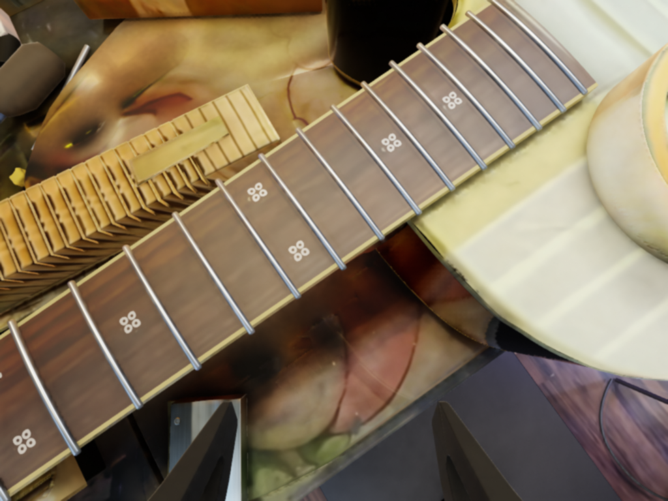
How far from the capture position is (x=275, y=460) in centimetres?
20.4

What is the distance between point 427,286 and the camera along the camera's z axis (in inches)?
6.78

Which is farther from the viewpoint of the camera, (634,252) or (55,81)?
(55,81)

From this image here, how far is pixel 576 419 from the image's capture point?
3.378 ft

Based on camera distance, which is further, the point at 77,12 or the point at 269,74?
the point at 77,12

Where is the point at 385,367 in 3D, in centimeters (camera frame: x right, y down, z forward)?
(3.5, 7.9, 21.5)

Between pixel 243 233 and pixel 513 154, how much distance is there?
4.46 inches

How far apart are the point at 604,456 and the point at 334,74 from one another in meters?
1.391

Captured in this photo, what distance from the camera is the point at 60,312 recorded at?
0.115 metres

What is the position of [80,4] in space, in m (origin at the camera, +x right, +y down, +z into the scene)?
(-0.206, -0.200, 0.258)

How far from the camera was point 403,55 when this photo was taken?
20.3 cm

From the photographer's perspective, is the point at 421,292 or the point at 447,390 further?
the point at 447,390

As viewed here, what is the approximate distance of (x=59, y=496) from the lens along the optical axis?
126mm

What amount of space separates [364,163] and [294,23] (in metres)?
0.223

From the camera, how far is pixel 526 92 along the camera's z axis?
126 millimetres

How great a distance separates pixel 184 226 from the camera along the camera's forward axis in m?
0.118

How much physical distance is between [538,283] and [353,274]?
0.407 ft
